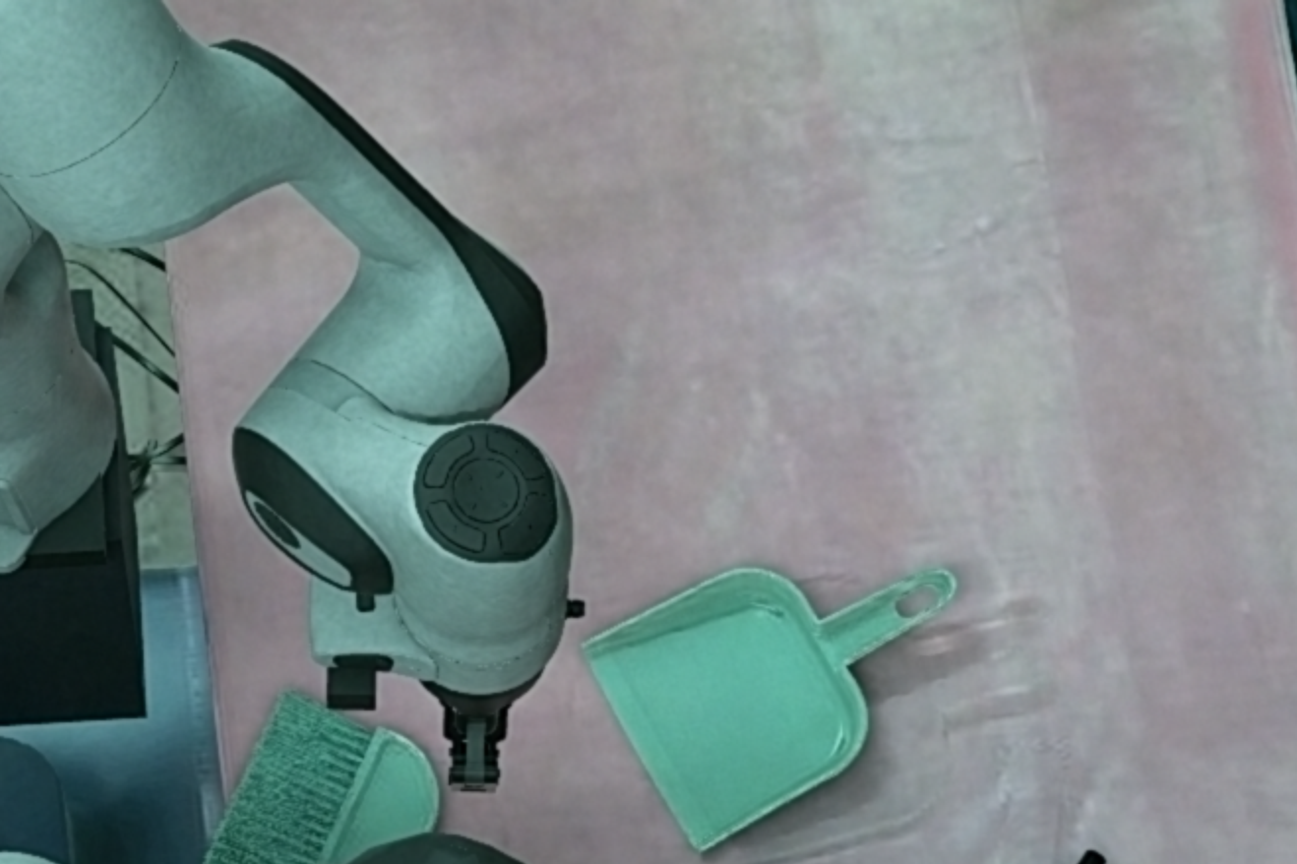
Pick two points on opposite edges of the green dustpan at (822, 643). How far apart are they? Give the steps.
True span ≈ 21.0 cm
Opposite edges: (636, 751), (948, 572)
Apparent span = √((948 - 636)² + (751 - 572)²) = 360 px
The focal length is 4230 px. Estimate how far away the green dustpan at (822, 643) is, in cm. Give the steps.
Distance from the camera = focal length × true span / apparent span = 4230 × 21.0 / 360 = 246.8 cm
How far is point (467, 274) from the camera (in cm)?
208.1
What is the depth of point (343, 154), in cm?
201.4
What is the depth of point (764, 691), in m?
2.496
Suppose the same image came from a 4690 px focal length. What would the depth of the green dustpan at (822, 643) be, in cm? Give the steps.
Distance from the camera = focal length × true span / apparent span = 4690 × 21.0 / 360 = 273.6 cm
